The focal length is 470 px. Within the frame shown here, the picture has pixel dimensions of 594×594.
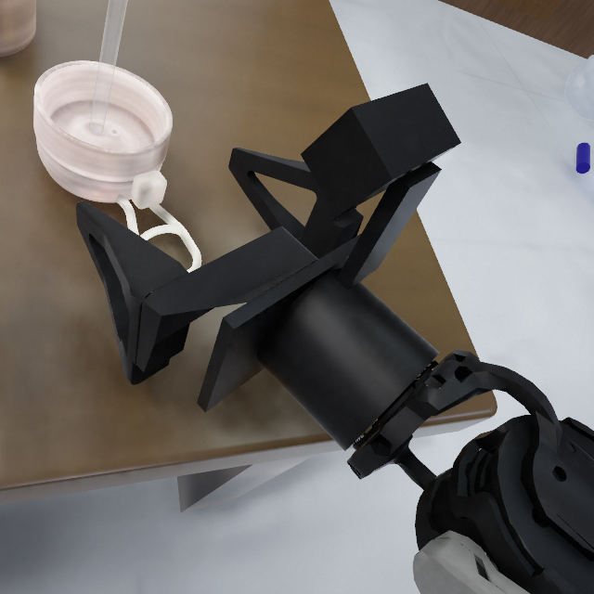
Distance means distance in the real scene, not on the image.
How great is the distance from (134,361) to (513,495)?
0.144 m

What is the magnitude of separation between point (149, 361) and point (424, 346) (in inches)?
4.25

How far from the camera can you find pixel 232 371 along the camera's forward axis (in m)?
0.192

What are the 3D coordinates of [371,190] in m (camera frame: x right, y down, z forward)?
(0.021, -0.030, 0.133)

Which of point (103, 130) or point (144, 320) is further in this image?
point (103, 130)

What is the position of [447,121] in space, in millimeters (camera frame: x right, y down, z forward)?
(48, -56, 151)

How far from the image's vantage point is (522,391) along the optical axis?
164 mm

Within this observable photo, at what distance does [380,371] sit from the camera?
0.574ft

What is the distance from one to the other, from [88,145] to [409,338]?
17.2 cm

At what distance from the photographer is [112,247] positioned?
0.178 meters

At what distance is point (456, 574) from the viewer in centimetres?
14.9

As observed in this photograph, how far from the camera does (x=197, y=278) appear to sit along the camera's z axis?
0.552ft

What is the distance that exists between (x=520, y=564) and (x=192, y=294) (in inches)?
5.28

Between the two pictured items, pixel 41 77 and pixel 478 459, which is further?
pixel 41 77

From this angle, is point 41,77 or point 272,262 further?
point 41,77

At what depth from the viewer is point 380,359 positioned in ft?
0.579

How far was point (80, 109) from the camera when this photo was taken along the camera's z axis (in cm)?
26.5
